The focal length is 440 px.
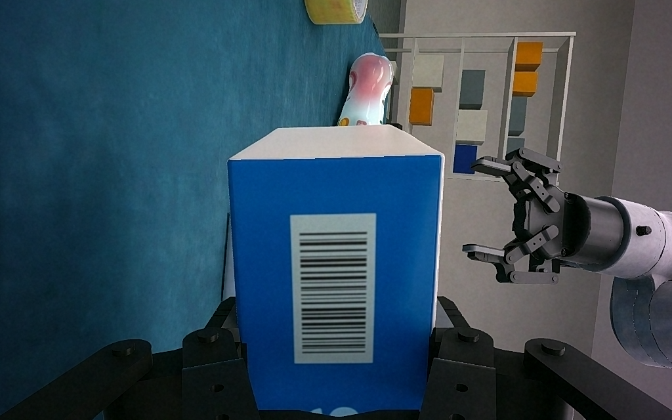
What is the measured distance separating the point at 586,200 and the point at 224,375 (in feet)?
1.586

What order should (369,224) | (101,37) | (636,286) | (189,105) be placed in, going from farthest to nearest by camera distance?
1. (636,286)
2. (189,105)
3. (101,37)
4. (369,224)

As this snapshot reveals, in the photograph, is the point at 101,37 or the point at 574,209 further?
the point at 574,209

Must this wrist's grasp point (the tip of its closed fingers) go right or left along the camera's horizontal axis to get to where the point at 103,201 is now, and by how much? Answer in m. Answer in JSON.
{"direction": "left", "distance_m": 0.120}

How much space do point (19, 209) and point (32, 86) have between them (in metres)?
0.051

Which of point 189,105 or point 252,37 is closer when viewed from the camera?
point 189,105

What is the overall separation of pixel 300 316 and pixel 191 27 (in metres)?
0.241

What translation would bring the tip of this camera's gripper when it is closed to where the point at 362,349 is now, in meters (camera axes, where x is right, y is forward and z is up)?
(0.007, -0.033, -0.002)

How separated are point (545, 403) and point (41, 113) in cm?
21.3

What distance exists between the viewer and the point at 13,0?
6.78 inches

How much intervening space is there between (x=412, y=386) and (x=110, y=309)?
0.609ft

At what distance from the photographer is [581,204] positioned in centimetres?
46.6

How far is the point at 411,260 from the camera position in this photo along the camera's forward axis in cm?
11.1

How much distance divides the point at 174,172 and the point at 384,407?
0.214m

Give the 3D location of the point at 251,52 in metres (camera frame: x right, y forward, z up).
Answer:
(-0.072, 0.370, 0.133)

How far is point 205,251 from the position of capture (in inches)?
12.89

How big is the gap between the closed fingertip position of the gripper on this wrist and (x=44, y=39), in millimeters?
169

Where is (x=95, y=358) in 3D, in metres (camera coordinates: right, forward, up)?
(-0.054, 0.099, -0.034)

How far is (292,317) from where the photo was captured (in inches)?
4.52

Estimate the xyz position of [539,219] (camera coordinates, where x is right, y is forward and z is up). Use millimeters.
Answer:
(217, 469, -10)

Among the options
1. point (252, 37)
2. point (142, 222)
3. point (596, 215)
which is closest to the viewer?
point (142, 222)

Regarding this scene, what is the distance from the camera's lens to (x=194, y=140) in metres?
0.301

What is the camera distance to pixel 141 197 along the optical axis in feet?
0.834

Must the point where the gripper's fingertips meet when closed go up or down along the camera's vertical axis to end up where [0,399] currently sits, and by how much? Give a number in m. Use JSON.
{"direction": "down", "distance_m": 0.043}

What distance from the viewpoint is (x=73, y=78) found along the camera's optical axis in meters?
0.202

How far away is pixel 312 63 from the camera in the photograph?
0.524 meters
